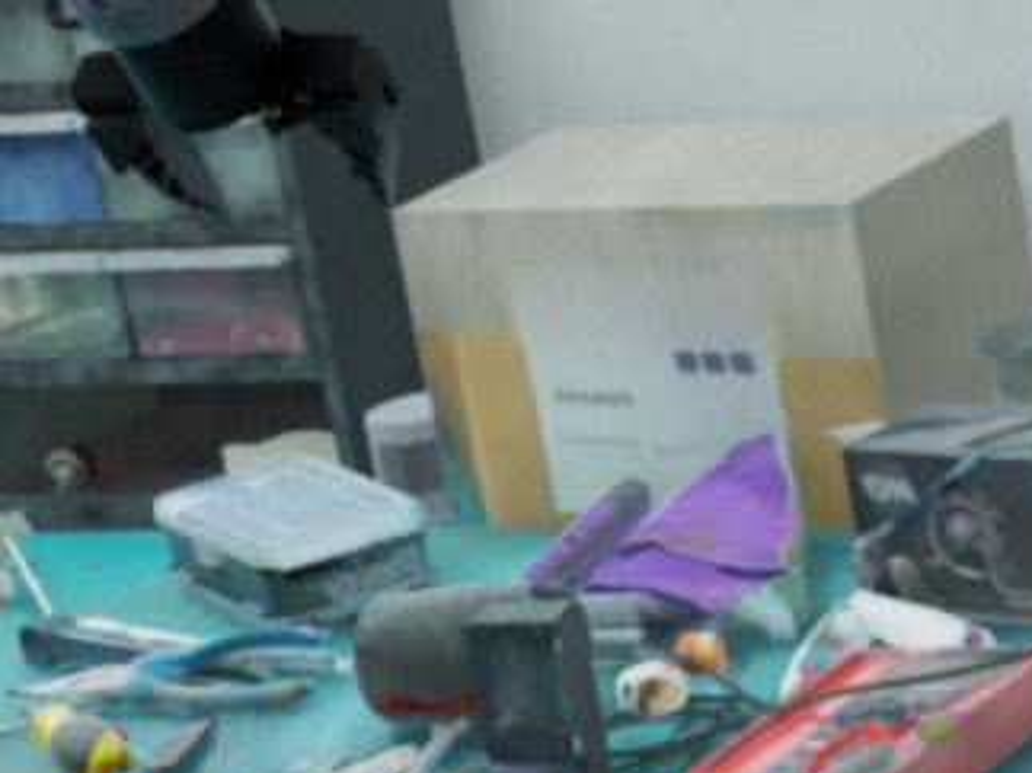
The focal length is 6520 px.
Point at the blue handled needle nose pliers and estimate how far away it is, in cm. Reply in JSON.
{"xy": [123, 685], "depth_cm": 319.2}
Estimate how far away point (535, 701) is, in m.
2.929
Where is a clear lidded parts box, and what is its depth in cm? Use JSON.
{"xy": [324, 570], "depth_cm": 326.4}
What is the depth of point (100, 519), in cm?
353.9
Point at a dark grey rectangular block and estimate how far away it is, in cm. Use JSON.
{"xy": [531, 681], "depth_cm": 292.6}
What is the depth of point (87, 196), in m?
3.468
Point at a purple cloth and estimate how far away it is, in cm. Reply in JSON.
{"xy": [762, 525], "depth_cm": 322.6}
